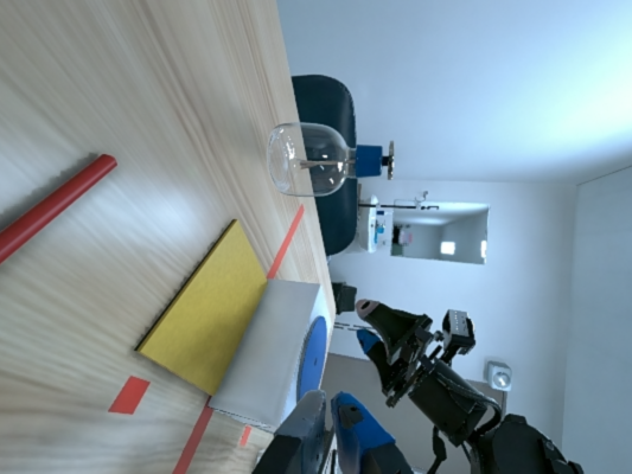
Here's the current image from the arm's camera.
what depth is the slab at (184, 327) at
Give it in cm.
about 20.2 cm
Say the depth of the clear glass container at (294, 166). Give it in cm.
about 29.2 cm
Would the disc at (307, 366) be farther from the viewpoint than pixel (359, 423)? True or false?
true
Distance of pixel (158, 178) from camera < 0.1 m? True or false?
false
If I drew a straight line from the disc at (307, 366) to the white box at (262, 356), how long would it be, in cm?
about 5.2 cm
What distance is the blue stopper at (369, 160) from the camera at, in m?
about 0.292 m
